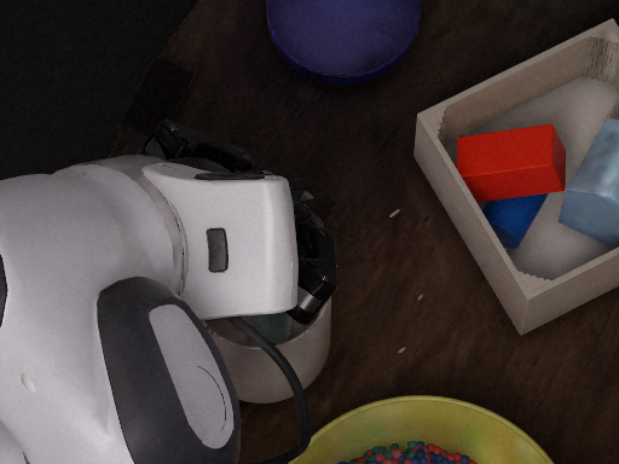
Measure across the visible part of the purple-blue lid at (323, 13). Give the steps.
Physical span ≈ 9.4 cm
Opposite edges: (266, 13), (420, 13)
Span in the image = 420 - 266 = 154 px
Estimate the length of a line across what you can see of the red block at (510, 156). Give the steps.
Physical span ≈ 4.0 cm
Opposite edges: (507, 130), (516, 198)
Span in the image = sqrt((516 - 507)^2 + (198 - 130)^2) = 69 px
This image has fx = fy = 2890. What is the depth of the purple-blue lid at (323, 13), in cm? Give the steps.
Depth = focal length * physical span / span in the image = 2890 * 9.4 / 154 = 176.4 cm
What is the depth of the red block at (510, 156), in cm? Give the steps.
Depth = focal length * physical span / span in the image = 2890 * 4.0 / 69 = 167.5 cm
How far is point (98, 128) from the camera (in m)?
2.453
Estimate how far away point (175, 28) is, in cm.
248.8
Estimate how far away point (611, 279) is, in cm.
168.1
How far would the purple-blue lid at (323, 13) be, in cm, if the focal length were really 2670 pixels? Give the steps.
Depth = focal length * physical span / span in the image = 2670 * 9.4 / 154 = 163.0 cm
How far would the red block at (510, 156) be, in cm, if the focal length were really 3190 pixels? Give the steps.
Depth = focal length * physical span / span in the image = 3190 * 4.0 / 69 = 184.9 cm
